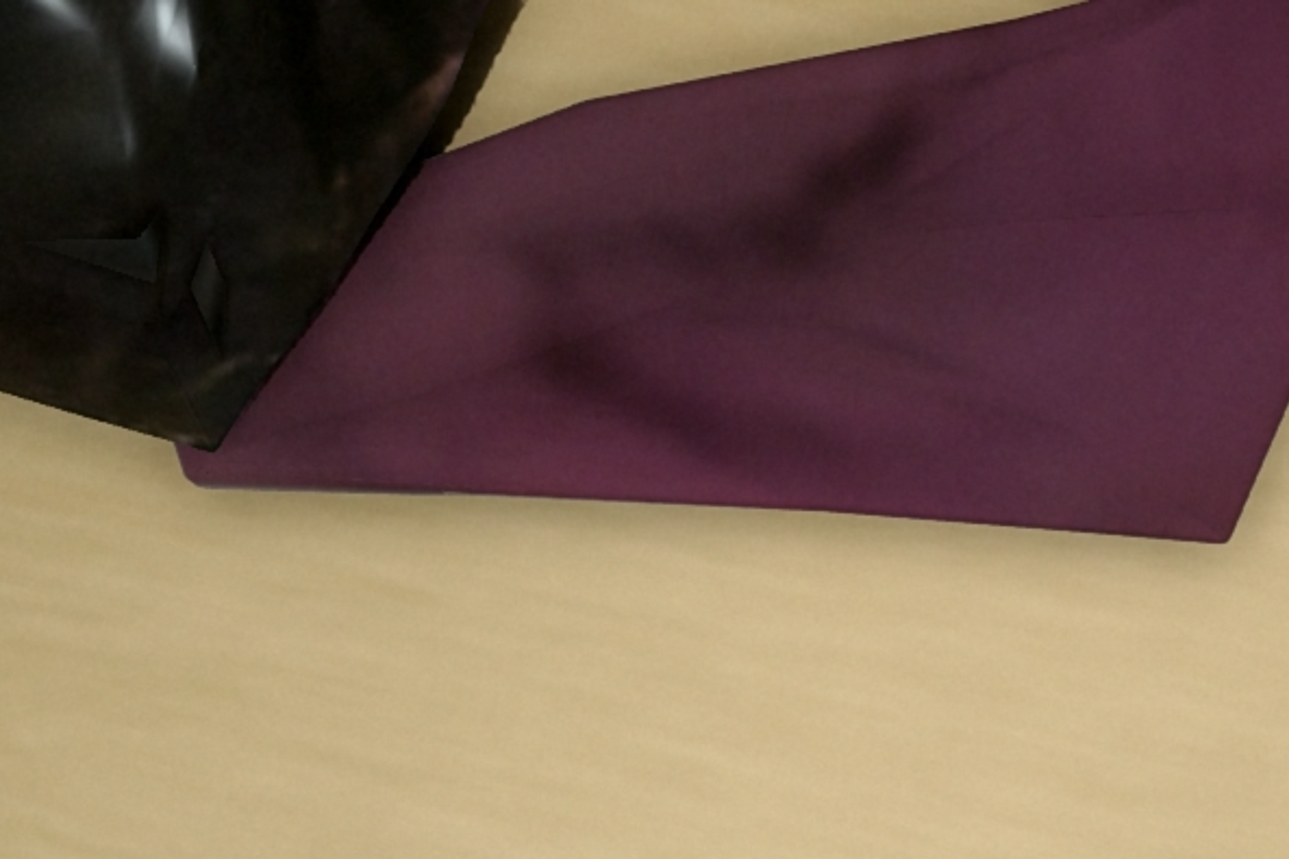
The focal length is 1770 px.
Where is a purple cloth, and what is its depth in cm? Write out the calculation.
Pixel: (1087, 259)
Opposite edges: (764, 508), (789, 61)
Apparent size = √((789 - 764)² + (508 - 61)²) = 448 px
True size ≈ 7.1 cm
Distance = focal length × true size / apparent size = 1770 × 7.1 / 448 = 28.1 cm
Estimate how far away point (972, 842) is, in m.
0.27
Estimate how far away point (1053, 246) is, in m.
0.27
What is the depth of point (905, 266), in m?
0.27
